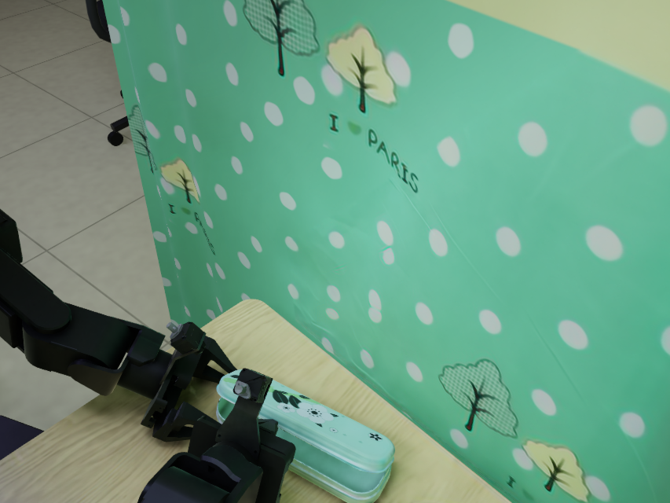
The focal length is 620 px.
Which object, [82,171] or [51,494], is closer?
[51,494]

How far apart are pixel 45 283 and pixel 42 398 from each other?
438mm

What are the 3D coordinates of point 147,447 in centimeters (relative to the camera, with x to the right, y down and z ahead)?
(-22.1, 23.1, 73.0)

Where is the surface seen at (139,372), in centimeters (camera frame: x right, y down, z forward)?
(-22.3, 13.7, 70.6)

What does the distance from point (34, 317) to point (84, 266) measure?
139.8 centimetres

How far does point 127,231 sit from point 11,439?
969 mm

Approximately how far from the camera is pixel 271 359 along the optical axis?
2.724 feet

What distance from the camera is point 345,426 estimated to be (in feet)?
2.285

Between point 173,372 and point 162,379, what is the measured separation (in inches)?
0.63

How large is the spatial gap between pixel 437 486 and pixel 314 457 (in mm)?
146

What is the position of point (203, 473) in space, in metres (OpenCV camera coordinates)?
(-0.118, 0.199, 0.554)

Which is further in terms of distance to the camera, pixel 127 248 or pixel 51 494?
pixel 127 248

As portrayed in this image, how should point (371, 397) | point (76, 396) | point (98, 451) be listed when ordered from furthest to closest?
point (76, 396)
point (371, 397)
point (98, 451)

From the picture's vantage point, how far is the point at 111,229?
213.3cm

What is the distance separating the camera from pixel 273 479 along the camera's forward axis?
0.589 metres

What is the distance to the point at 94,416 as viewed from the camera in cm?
75.8

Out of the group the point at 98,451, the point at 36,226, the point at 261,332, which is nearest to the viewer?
the point at 98,451

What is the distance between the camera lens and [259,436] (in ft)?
1.924

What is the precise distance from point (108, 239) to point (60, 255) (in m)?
0.158

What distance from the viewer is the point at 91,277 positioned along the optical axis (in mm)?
1958

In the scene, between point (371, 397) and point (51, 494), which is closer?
point (51, 494)

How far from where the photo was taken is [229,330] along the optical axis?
86.5 centimetres

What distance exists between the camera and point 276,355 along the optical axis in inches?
32.89
